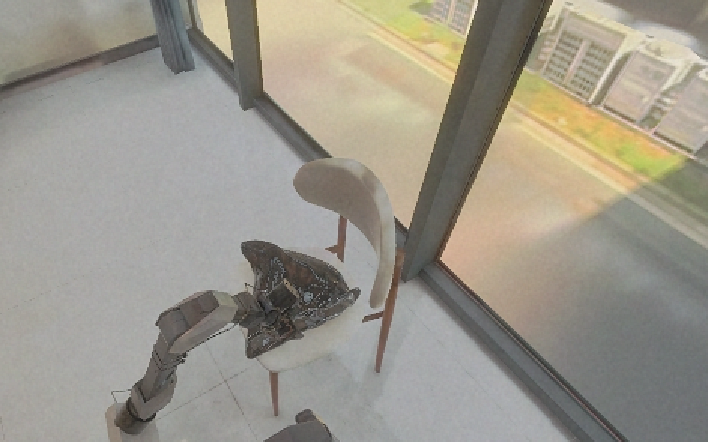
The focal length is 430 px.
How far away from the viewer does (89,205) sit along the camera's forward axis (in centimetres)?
202.9

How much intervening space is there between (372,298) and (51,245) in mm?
1716

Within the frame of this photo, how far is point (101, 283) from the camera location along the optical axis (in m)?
1.732

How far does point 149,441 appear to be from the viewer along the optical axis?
969mm

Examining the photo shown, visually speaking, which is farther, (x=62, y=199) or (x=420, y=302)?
(x=62, y=199)

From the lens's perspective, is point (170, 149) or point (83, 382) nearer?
point (83, 382)

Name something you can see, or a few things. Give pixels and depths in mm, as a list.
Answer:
- white chair (354, 205): 1216 mm

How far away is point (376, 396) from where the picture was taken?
1.557m

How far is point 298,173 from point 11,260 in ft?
5.196

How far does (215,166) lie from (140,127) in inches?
24.84

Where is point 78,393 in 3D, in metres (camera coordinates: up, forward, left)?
(-0.658, 1.408, 1.047)

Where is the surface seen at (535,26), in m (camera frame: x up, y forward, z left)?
(0.461, 1.194, -0.419)

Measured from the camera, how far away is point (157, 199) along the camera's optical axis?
2.097 m

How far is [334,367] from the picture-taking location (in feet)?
5.278

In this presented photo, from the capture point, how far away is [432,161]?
1.450 meters

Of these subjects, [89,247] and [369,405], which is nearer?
[369,405]

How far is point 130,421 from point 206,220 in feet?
4.048

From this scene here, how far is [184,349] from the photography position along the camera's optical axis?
2.556 feet
